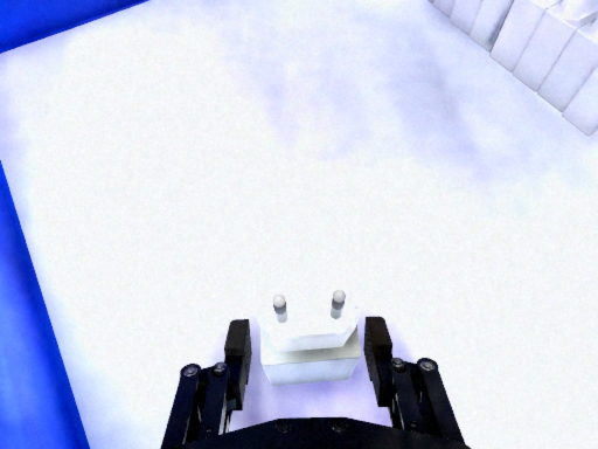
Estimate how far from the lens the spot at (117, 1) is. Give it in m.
0.336 m
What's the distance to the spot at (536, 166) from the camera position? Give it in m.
0.250 m
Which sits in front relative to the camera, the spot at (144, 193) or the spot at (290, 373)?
The spot at (290, 373)
